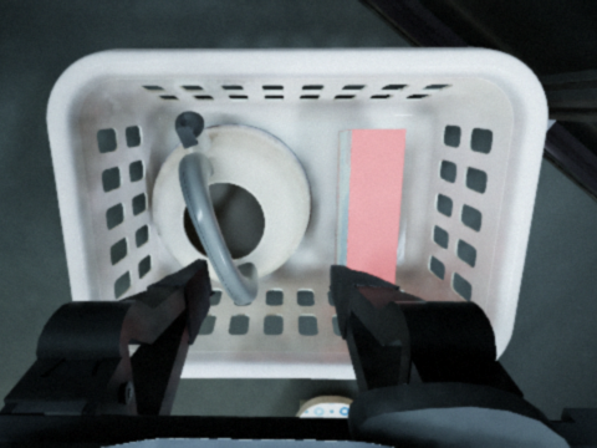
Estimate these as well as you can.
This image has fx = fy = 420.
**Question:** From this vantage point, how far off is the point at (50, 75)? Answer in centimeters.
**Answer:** 32.0

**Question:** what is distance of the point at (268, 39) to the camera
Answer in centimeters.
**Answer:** 32.0

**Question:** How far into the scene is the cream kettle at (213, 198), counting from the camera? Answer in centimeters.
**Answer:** 34.3

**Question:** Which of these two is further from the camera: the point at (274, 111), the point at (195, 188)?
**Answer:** point at (274, 111)

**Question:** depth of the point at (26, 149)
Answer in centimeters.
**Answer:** 33.5

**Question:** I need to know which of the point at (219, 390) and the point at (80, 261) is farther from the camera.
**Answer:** point at (219, 390)

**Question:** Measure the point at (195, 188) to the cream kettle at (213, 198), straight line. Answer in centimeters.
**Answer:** 11.8

